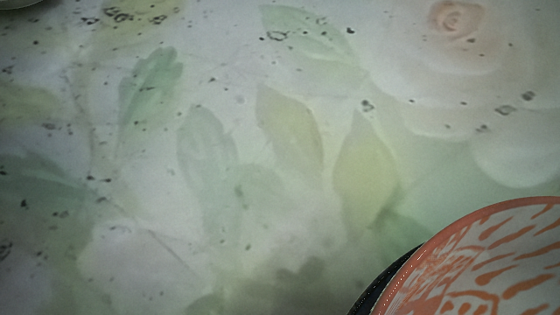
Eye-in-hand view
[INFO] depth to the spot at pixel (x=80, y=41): 0.217 meters.
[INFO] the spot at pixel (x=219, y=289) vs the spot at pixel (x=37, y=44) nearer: The spot at pixel (x=219, y=289).
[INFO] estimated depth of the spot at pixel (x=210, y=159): 0.198 meters.
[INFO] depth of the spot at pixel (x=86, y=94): 0.205 meters.
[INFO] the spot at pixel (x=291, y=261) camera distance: 0.182 meters.
